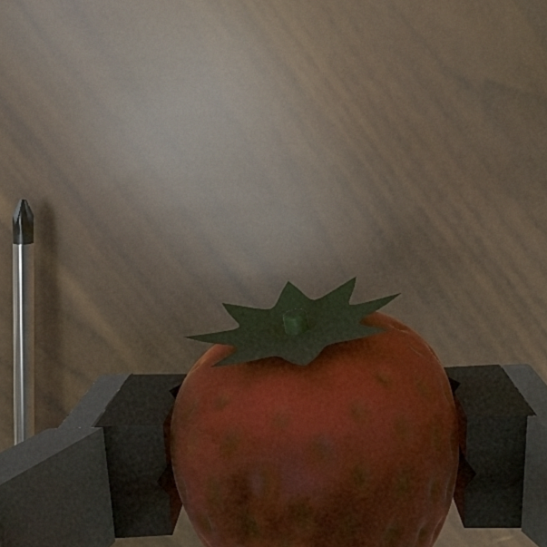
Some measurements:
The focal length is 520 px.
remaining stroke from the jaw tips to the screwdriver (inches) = 2.9
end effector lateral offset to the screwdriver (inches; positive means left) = 3.8
